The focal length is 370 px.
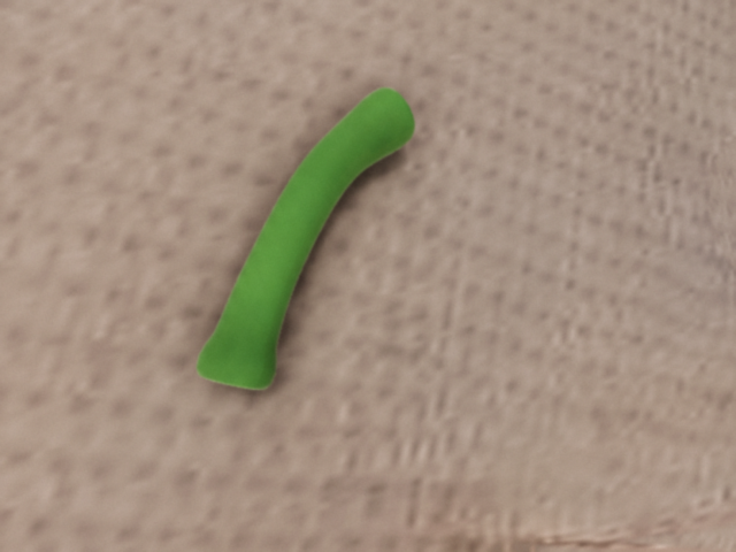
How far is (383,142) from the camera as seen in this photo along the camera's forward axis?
9.1 cm

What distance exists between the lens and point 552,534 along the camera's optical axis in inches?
3.85

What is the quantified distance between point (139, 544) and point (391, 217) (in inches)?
3.68

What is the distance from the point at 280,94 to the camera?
3.90 inches

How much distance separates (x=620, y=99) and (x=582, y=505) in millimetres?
129

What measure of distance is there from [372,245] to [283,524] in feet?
0.229

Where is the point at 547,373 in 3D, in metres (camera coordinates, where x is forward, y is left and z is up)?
(0.107, -0.052, -0.028)

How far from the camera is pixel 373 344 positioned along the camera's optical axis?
0.096 m

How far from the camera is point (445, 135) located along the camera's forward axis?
0.360ft

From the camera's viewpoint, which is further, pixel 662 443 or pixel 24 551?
pixel 662 443

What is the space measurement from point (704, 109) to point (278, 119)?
154 millimetres

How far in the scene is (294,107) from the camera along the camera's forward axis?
0.100 m

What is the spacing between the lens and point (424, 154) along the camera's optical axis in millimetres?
107

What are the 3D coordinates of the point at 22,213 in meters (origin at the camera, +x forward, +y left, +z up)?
(0.081, 0.075, 0.014)

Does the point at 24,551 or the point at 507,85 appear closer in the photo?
the point at 24,551

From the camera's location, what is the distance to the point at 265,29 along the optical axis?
101mm

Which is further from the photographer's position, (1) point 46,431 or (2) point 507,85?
(2) point 507,85

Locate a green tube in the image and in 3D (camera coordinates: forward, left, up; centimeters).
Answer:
(259, 282), at (7.9, 2.3, -0.1)
